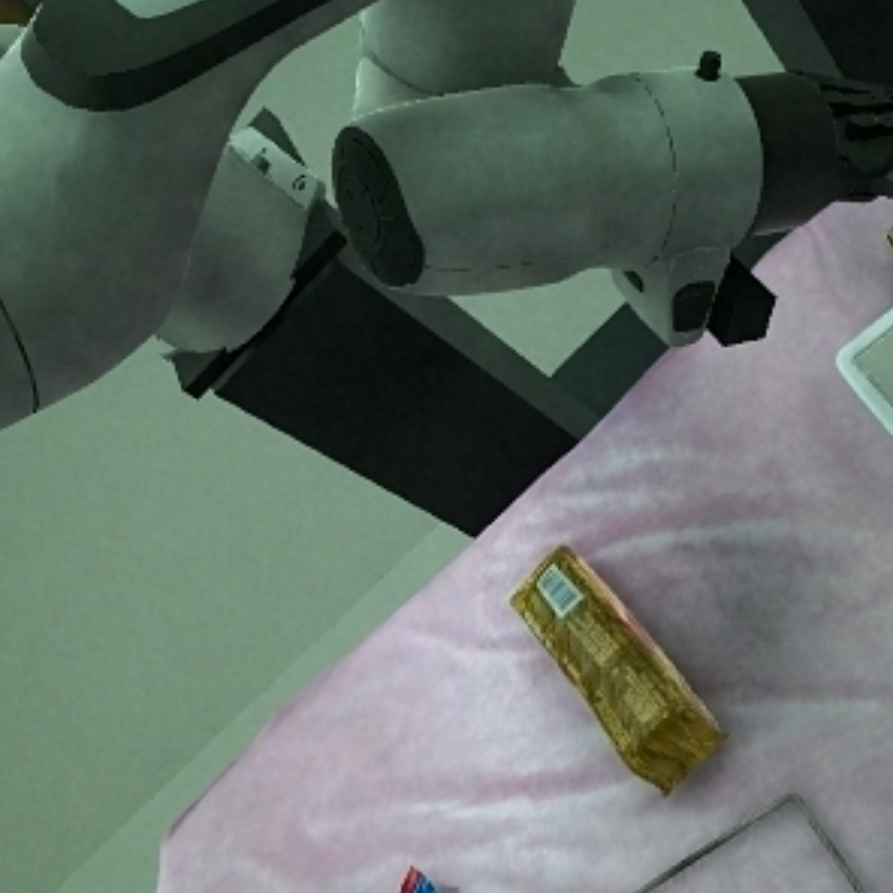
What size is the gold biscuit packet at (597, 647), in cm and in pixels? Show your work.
Real size ≈ 16.4 cm
Endpoints: (537, 569), (693, 771)
Apparent size = √((693 - 537)² + (771 - 569)²) = 255 px
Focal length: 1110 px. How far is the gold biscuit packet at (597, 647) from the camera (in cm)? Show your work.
Distance from the camera = focal length × real size / apparent size = 1110 × 16.4 / 255 = 71.4 cm
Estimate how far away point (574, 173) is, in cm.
46.2
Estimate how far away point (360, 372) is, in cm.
87.8
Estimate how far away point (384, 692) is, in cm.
85.1
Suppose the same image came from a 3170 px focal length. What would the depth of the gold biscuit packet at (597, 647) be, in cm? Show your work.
Distance from the camera = focal length × real size / apparent size = 3170 × 16.4 / 255 = 203.9 cm
